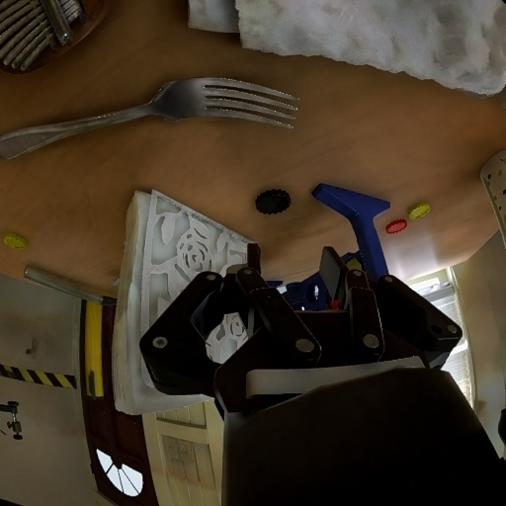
required lateral move for the surface at (125,191): left
the black token at (269,206) camera depth: 9 in
nearest to gripper (the surface at (420,168) | the surface at (190,183)): the surface at (190,183)
gripper-frame up/down to the surface at (125,191): up by 2 in
